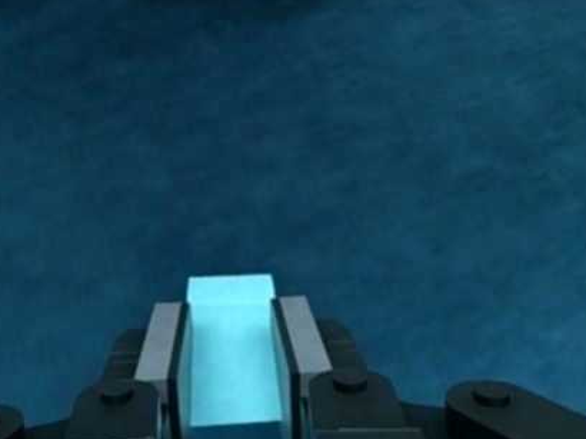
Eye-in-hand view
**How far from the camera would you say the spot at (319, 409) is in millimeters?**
107mm

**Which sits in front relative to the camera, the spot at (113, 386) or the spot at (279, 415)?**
the spot at (113, 386)

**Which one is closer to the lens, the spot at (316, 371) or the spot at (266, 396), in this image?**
the spot at (316, 371)

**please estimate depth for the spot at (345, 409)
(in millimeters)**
106mm

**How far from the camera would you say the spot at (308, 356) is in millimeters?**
125mm

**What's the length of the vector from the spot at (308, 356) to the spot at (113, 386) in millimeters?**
32mm

